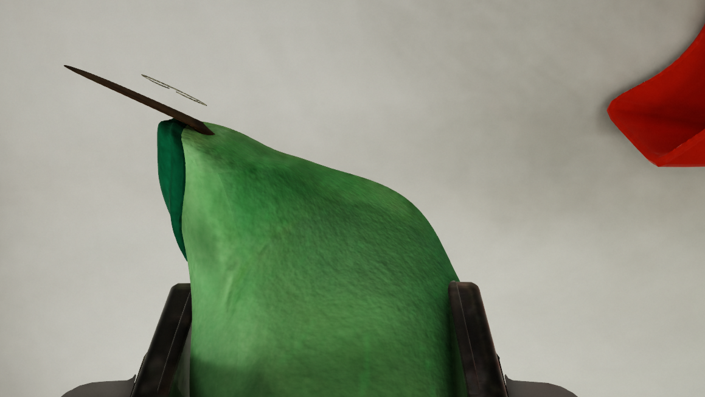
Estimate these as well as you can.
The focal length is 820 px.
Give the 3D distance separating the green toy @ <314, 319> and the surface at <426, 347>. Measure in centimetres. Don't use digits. two centimetres
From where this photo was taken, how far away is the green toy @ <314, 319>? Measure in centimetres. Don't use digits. thirteen centimetres
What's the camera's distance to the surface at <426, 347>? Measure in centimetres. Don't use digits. fourteen centimetres
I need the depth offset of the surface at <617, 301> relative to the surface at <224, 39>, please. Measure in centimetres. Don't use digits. five centimetres
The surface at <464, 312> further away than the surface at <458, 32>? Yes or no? no
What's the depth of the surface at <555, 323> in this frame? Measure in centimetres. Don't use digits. thirty-two centimetres
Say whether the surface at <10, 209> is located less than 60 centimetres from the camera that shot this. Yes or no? yes
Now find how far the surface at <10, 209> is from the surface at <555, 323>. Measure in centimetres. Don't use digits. twenty-one centimetres
